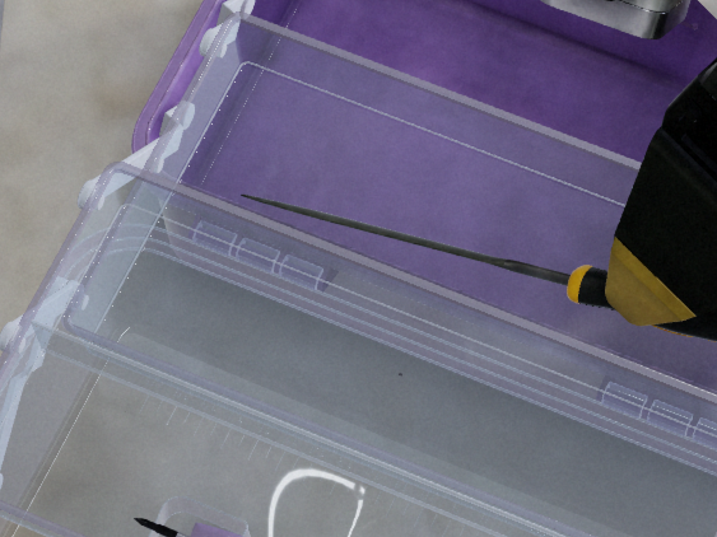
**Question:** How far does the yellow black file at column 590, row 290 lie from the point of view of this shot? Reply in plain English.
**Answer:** Along the camera's viewing axis, the yellow black file at column 590, row 290 is 3.8 feet out.

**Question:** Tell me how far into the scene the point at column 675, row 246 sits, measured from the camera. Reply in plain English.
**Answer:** The point at column 675, row 246 lies at roughly 3.7 feet from the camera.

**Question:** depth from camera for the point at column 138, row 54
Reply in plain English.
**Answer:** The distance from the camera to the point at column 138, row 54 is 4.4 feet.

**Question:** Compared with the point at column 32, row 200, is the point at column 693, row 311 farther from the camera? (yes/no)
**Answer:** no

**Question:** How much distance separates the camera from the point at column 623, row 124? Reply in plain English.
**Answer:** The point at column 623, row 124 appears at a camera distance of 4.3 feet.

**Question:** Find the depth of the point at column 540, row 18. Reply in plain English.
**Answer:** The point at column 540, row 18 lies at roughly 4.3 feet from the camera.

